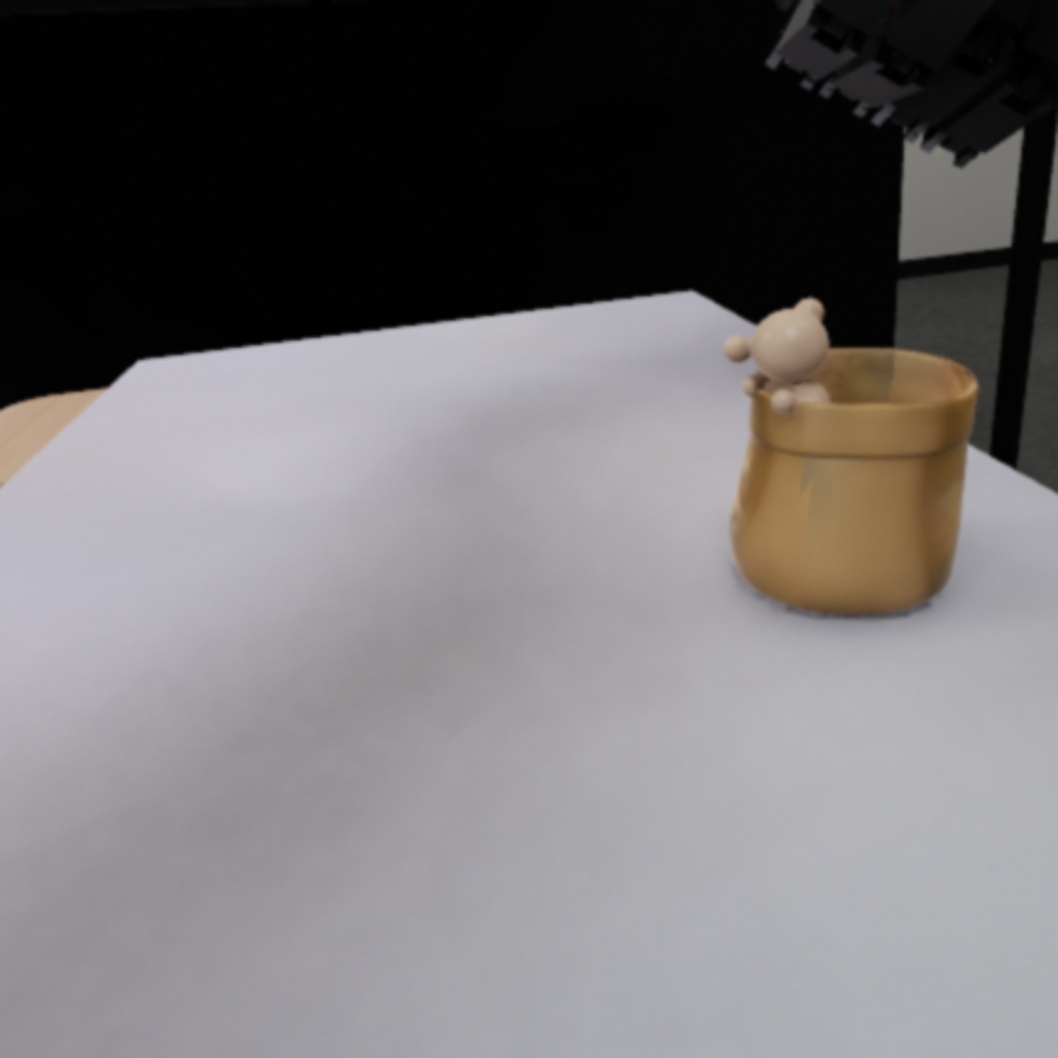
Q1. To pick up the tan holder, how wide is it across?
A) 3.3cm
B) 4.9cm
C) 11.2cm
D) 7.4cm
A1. D

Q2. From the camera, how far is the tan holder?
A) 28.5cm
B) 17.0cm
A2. A

